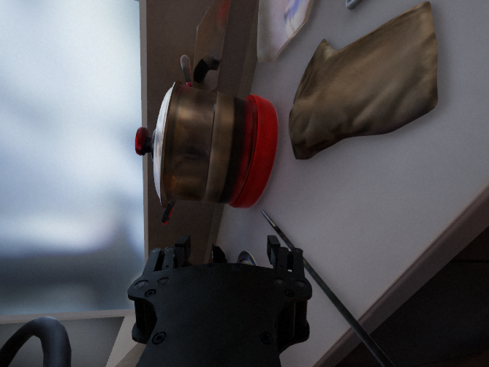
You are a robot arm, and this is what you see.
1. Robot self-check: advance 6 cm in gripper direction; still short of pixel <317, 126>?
nope
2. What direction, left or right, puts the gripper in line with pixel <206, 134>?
Left, as far as I can tell.
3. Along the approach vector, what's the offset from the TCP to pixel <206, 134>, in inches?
I'd say 5.3 in.
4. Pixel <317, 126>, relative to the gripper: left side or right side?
Pixel <317, 126>? right.
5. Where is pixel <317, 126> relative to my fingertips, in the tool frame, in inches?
In the end effector's own frame, reaching pixel <317, 126> takes a move of 3.5 in to the right, 4.4 in up and 1.3 in forward.
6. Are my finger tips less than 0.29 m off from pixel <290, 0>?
nope
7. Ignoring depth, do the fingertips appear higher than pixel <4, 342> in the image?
Yep.
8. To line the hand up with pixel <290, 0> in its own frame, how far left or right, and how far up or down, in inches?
Go 3.5 in to the right and 13.0 in up.
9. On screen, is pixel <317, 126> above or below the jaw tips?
In the picture, pixel <317, 126> is above the jaw tips.
